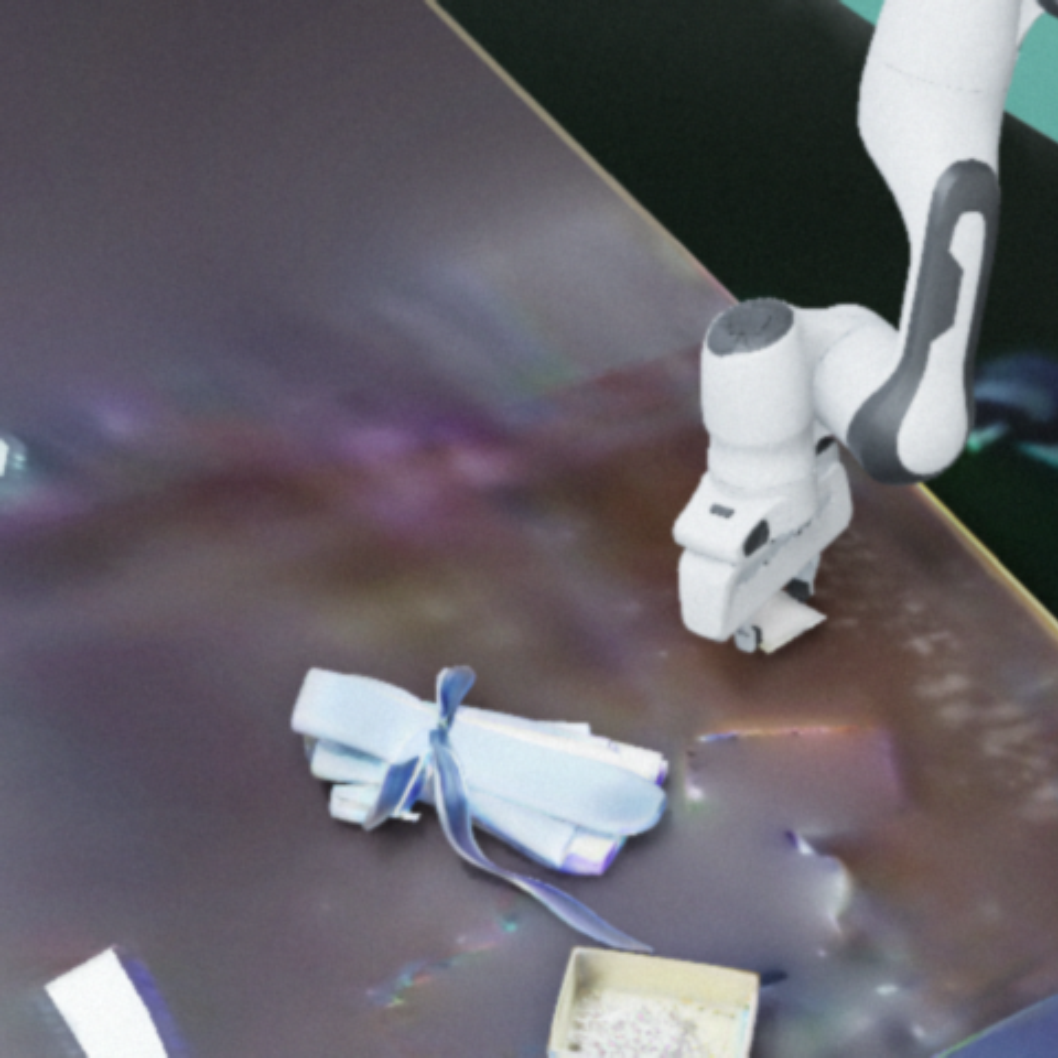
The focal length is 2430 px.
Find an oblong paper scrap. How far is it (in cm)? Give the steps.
Pixel: (115, 1032)
Endpoints: (77, 1037), (140, 1000)
Apparent size = √((140 - 77)² + (1037 - 1000)²) = 73 px
Physical size ≈ 5.1 cm
Distance = focal length × physical size / apparent size = 2430 × 5.1 / 73 = 169.8 cm
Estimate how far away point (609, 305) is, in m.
2.46
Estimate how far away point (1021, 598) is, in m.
2.14
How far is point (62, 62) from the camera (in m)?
2.80
